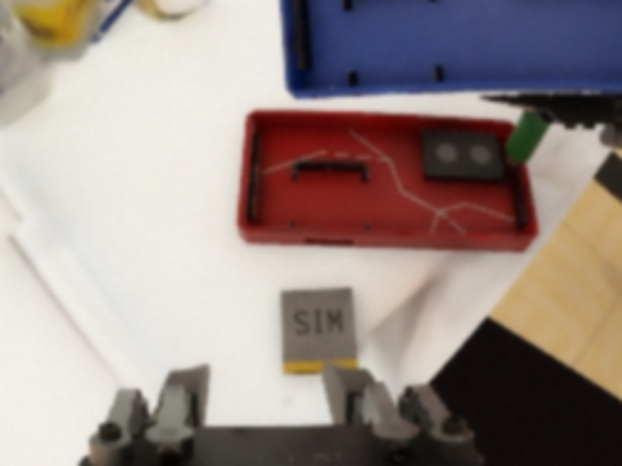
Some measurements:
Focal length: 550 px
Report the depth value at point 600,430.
The camera is 59.5 cm from point 600,430.

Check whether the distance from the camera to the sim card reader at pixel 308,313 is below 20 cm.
no

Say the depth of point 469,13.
It's roughly 22.0 cm from the lens.

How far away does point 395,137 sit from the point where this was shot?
Estimated at 34.2 cm.

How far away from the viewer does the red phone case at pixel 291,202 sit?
It's 32.0 cm away.

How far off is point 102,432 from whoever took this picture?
Depth: 10.7 cm.

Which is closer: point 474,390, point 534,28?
Should be point 534,28.

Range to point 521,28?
Depth: 21.1 cm.

